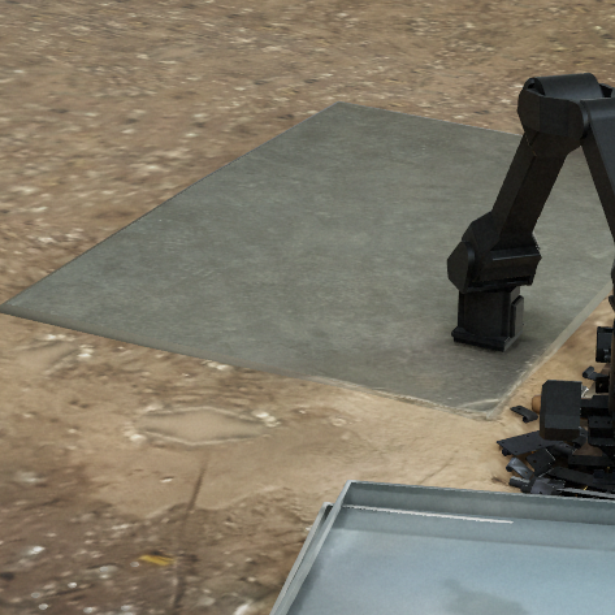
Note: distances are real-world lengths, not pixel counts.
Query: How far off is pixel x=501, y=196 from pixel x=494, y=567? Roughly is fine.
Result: 0.5 m
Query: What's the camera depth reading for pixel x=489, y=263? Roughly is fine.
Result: 2.0 m
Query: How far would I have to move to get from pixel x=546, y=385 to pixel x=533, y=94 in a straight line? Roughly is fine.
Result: 0.3 m
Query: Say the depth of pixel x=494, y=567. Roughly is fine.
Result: 1.6 m
